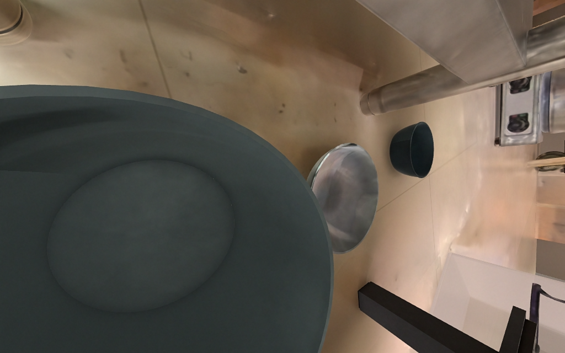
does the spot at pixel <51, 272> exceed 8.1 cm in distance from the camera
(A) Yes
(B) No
A
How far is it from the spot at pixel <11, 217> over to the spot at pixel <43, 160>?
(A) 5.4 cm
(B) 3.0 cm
A
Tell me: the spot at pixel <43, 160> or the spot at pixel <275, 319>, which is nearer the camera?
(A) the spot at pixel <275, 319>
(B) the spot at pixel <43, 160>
B
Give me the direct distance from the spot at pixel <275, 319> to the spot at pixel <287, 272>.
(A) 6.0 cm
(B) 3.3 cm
B
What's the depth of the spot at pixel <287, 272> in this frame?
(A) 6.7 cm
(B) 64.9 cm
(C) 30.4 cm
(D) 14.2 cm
D
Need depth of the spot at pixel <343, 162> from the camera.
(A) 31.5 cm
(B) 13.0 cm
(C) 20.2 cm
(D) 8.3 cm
A
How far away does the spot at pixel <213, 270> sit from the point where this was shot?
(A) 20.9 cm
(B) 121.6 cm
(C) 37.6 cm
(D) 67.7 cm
A
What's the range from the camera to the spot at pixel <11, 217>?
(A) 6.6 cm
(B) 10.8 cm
B
